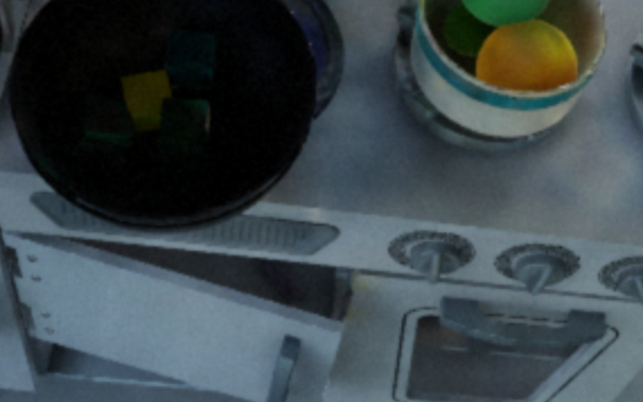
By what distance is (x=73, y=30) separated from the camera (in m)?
0.710

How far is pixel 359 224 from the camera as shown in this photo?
75.5 cm

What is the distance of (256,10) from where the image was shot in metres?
0.712

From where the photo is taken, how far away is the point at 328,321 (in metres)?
0.797

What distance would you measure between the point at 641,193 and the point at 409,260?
167 mm

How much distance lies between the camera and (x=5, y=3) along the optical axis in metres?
0.649

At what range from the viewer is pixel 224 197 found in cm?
69.8

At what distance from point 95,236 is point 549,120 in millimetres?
314

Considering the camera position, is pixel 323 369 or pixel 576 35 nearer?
pixel 576 35

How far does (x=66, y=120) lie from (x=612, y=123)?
363mm

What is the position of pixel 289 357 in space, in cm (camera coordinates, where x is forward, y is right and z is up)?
(81.0, -2.1, -10.9)

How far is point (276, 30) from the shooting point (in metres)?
0.709

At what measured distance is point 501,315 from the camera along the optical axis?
856 mm

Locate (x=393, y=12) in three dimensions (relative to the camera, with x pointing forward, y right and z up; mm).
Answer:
(814, 51, 135)

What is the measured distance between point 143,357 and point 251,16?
334mm

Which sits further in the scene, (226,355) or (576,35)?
(226,355)

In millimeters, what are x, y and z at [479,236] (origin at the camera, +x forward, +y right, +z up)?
(745, 103, -23)

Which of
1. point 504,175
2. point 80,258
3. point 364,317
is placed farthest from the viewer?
point 364,317

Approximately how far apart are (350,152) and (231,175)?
86mm

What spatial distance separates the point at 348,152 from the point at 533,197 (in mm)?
126

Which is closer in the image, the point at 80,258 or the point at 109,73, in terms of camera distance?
the point at 109,73

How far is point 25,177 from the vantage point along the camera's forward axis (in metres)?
0.725

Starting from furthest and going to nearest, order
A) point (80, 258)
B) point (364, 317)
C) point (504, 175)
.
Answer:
point (364, 317) > point (80, 258) > point (504, 175)
